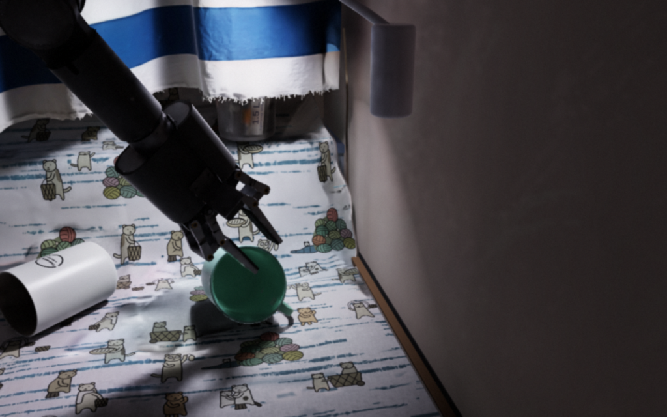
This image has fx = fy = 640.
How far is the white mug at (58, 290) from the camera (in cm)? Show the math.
Physical span ≈ 7.8 cm
Opposite edges: (42, 256), (71, 316)
Span in pixels = √((71 − 42)² + (316 − 256)²) = 67 px
Distance = focal length × physical span ÷ span in pixels = 640 × 7.8 ÷ 67 = 74.5 cm
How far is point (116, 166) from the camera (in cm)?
58.7
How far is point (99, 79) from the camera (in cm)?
51.5
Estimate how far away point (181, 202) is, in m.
0.610
